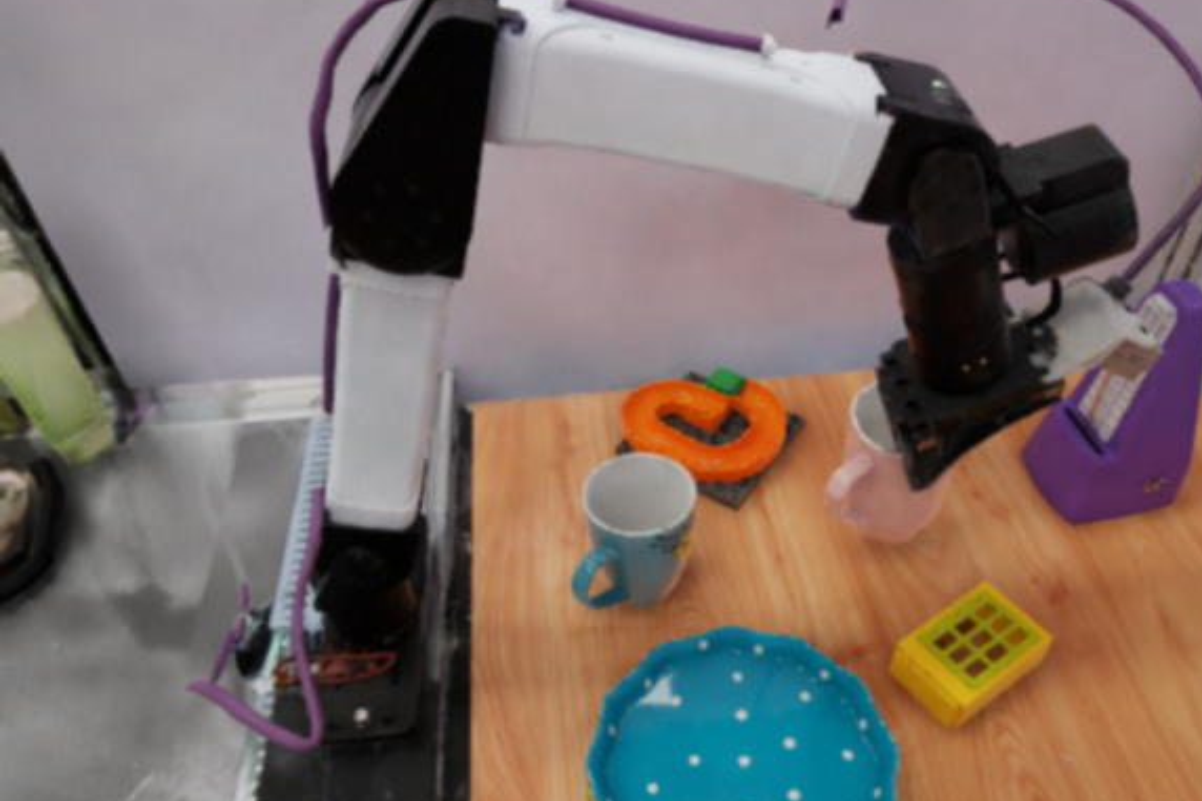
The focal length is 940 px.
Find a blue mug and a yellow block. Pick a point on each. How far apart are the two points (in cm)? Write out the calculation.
Blue mug: at (656, 539), depth ≈ 66.0 cm
Yellow block: at (955, 705), depth ≈ 64.9 cm
Difference in the image plane ≈ 23.5 cm
Depth difference = 66.0 - 64.9 = 1.1 cm
Total distance = √(difference in the image plane² + depth difference²) = √(23.5² + 1.1²) = 23.5 cm
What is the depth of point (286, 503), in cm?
80.9
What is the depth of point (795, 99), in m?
0.42
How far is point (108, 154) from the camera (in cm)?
75.0
